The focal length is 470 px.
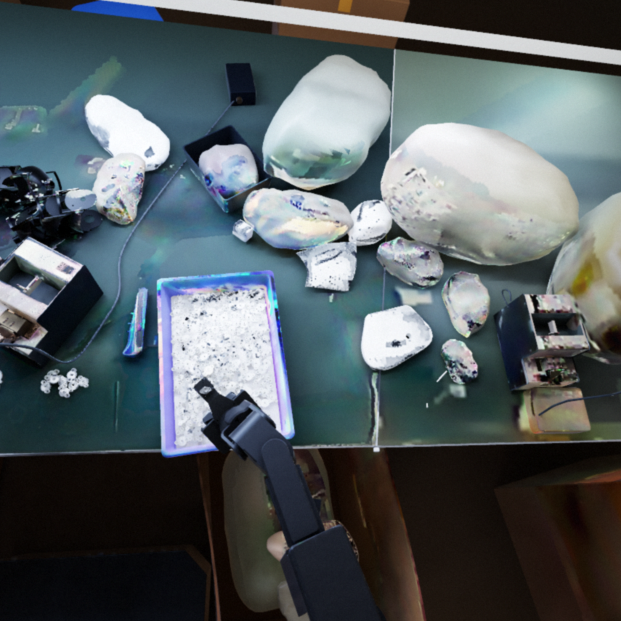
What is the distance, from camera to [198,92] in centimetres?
130.2

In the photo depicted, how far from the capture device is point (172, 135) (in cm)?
123.7

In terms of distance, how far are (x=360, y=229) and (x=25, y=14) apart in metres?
1.139

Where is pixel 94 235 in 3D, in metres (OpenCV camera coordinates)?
(-0.499, -0.174, 1.105)

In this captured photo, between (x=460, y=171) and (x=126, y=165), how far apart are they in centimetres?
77.6

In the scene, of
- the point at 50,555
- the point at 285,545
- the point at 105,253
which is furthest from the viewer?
the point at 50,555

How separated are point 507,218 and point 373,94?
457 mm

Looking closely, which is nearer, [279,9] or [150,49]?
[279,9]

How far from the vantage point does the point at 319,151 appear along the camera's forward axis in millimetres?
1021

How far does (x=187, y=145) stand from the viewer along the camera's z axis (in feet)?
3.759

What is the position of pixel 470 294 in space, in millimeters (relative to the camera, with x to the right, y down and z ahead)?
(385, -39, 1123)

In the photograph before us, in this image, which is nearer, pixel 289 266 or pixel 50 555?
pixel 289 266

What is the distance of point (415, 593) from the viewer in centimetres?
106.1

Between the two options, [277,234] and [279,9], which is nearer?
[279,9]

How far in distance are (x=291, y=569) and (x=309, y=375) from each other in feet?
1.469

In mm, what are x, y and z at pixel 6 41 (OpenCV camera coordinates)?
(-823, -731, 1278)

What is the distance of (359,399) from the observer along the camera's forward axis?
1046 mm

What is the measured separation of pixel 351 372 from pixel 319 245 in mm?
319

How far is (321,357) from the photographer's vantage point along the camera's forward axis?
3.509ft

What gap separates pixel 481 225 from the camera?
3.506 feet

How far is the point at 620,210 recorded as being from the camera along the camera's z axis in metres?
1.003

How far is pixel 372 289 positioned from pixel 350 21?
576 millimetres

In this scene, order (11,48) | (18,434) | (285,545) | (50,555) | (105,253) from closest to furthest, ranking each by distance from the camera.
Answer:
(18,434) < (105,253) < (285,545) < (11,48) < (50,555)
